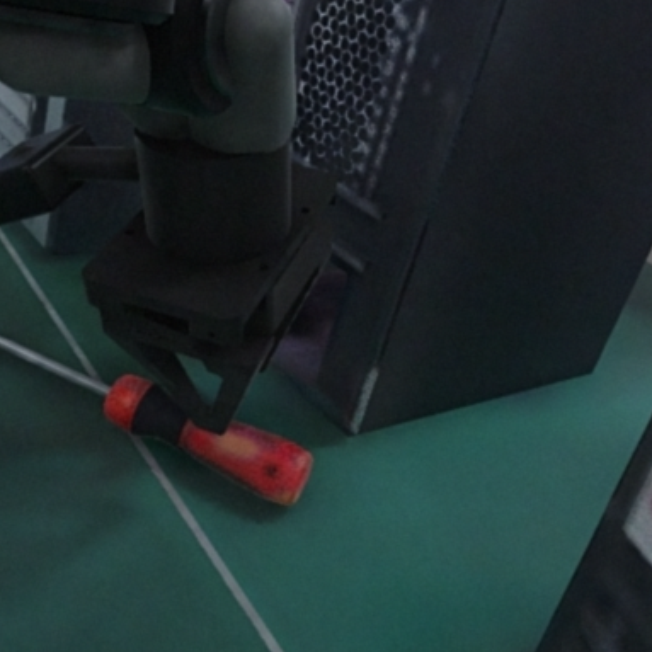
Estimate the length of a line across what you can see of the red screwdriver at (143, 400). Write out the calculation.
Physical span ≈ 2.6 cm
Edge pixels: (128, 432), (152, 383)
Span in the image = √((152 - 128)² + (432 - 383)²) = 55 px
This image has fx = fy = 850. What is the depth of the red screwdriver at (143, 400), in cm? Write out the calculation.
Depth = focal length · physical span / span in the image = 850 · 2.6 / 55 = 40.2 cm
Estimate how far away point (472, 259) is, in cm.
45.9
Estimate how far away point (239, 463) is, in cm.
39.8
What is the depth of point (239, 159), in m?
0.289
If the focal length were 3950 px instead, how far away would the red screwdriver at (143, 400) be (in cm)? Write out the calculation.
Depth = focal length · physical span / span in the image = 3950 · 2.6 / 55 = 186.7 cm
